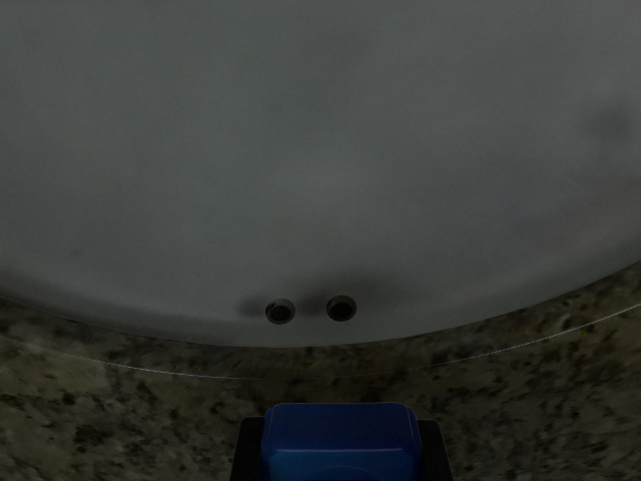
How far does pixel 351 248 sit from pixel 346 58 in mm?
103

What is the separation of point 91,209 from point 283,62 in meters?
0.131

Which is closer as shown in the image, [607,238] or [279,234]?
[607,238]

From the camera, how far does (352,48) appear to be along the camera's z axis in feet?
0.742

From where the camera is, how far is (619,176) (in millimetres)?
193

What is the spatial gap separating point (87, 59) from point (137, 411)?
181mm

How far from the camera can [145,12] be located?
8.74 inches

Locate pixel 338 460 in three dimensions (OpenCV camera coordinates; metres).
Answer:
(0.004, 0.052, 0.099)

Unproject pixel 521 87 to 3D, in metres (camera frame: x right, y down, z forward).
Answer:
(0.103, -0.078, 0.213)

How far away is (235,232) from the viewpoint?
0.763 feet

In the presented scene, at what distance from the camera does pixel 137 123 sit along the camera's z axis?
0.230 metres

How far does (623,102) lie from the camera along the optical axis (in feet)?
0.642

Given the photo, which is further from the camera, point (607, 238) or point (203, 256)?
point (203, 256)

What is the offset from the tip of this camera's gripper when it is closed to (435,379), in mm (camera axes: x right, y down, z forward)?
(42, 2, 54)

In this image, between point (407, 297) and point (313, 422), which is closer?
point (313, 422)

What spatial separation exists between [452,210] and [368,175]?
49 millimetres

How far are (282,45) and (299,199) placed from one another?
0.084 meters

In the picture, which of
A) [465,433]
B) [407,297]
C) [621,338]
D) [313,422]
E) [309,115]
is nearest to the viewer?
[313,422]

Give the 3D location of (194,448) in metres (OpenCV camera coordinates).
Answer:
(-0.059, 0.098, 0.197)

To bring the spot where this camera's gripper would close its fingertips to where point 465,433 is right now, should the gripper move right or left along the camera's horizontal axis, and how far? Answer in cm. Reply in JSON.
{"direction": "right", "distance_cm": 6.0}

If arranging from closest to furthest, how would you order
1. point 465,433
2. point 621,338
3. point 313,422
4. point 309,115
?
point 313,422
point 621,338
point 465,433
point 309,115

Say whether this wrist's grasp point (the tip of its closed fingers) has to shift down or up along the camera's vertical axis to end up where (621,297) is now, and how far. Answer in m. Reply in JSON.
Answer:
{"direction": "up", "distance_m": 0.033}

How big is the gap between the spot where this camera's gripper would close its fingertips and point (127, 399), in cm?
11.1

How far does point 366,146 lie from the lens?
232 millimetres

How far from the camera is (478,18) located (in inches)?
8.42

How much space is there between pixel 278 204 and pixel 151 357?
0.337 feet

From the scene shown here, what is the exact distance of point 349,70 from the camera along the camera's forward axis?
0.749 feet
